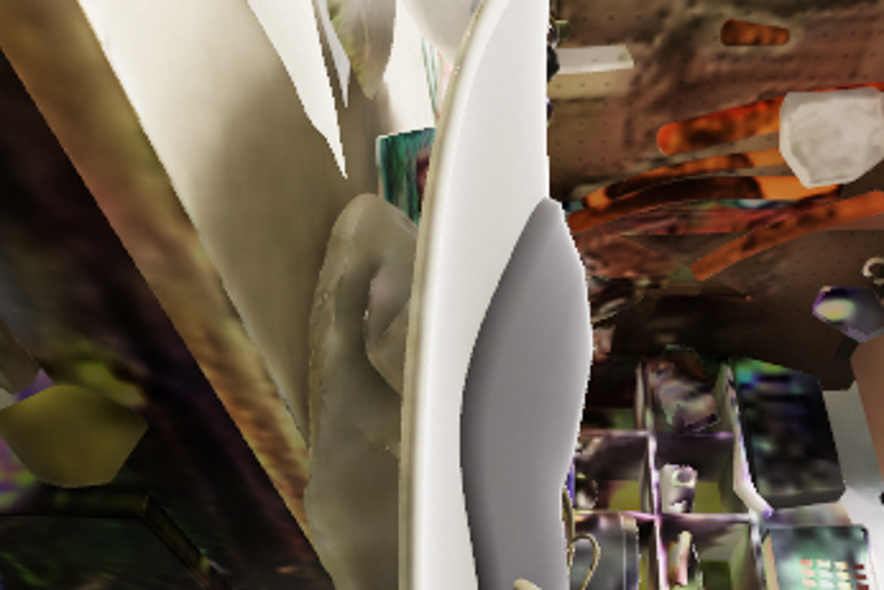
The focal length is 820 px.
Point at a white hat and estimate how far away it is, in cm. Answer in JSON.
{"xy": [466, 501], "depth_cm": 21.5}
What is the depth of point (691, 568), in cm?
100.1
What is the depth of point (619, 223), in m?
0.988
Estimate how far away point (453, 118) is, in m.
0.151
